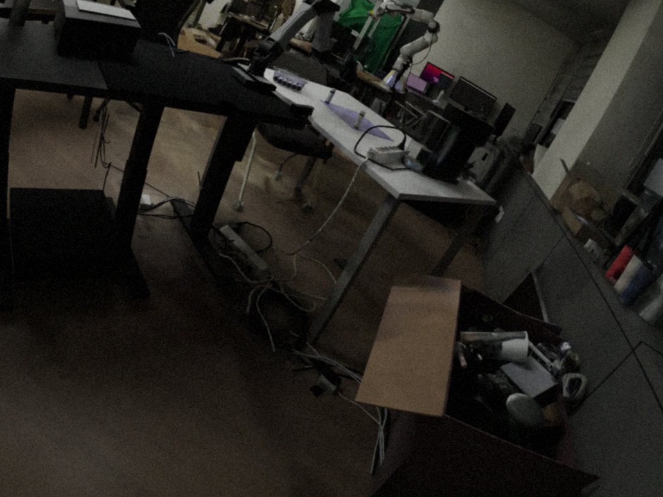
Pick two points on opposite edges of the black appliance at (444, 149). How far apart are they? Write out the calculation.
Actual size: about 30.0 cm
Endpoints: (430, 177), (464, 110)
Apparent size = sqrt((464 - 430)^2 + (177 - 110)^2) = 75 px
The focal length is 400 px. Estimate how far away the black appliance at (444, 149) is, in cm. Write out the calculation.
Distance = focal length * actual size / apparent size = 400 * 30.0 / 75 = 160.0 cm
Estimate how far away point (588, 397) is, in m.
1.082
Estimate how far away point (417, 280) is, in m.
1.428
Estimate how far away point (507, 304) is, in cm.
208.7
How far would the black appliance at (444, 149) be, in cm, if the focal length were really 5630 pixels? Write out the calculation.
Distance = focal length * actual size / apparent size = 5630 * 30.0 / 75 = 2252.0 cm
